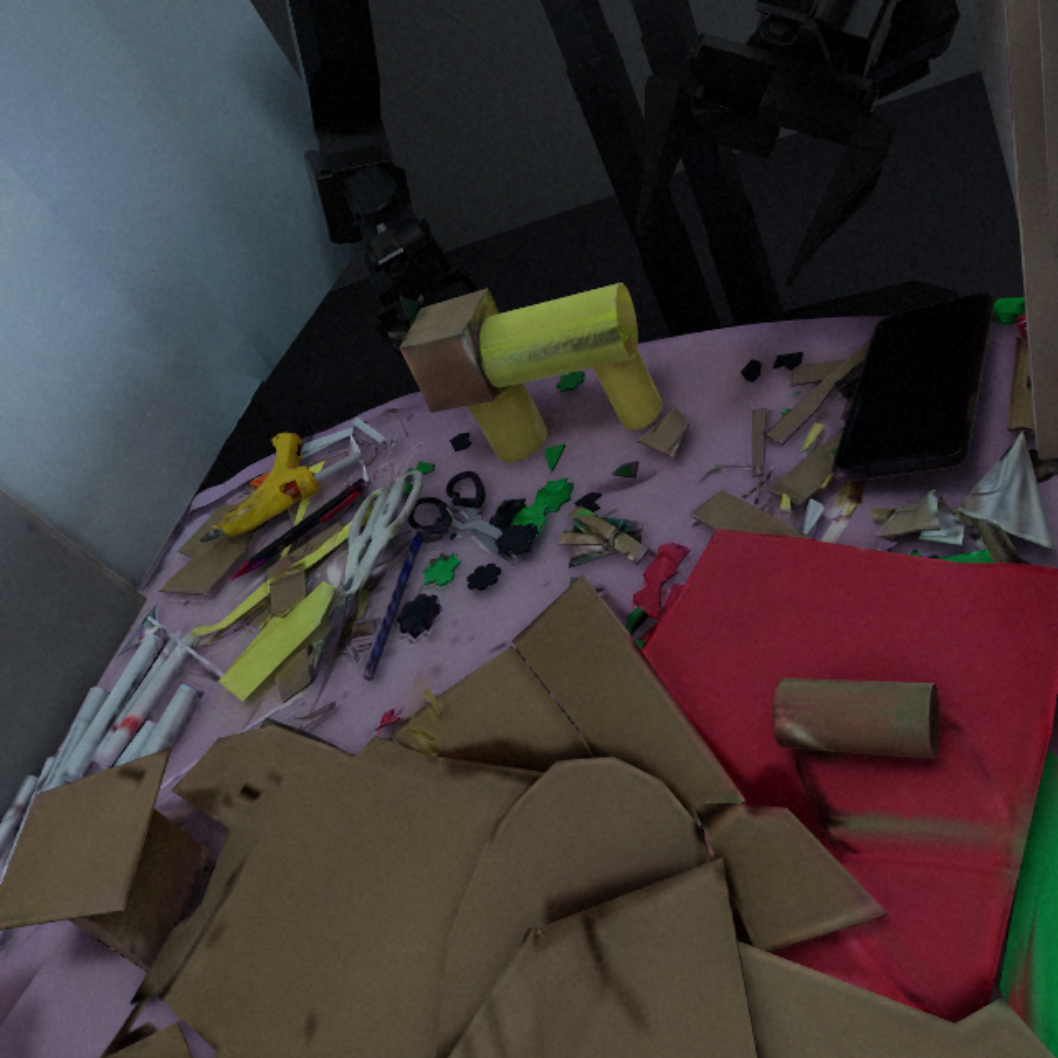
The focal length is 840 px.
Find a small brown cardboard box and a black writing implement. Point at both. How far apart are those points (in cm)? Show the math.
Small brown cardboard box: pixel (144, 890), depth ≈ 52.2 cm
Black writing implement: pixel (280, 544), depth ≈ 77.5 cm
Difference across the image ≈ 21.1 cm
Depth difference = 77.5 − 52.2 = 25.3 cm
Total distance = √(difference across the image² + depth difference²) = √(21.1² + 25.3²) = 32.9 cm
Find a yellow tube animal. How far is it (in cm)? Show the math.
Location: (442, 347)
Edges: (415, 381), (644, 364)
Size in pixels = √((644 − 415)² + (381 − 364)²) = 230 px
Real size ≈ 18.2 cm
Distance from the camera = focal length × real size / size in pixels = 840 × 18.2 / 230 = 66.5 cm
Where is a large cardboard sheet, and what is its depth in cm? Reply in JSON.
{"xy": [336, 876], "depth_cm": 50.1}
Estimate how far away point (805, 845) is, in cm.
37.5
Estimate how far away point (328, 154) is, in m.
1.042
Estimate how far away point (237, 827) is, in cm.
55.7
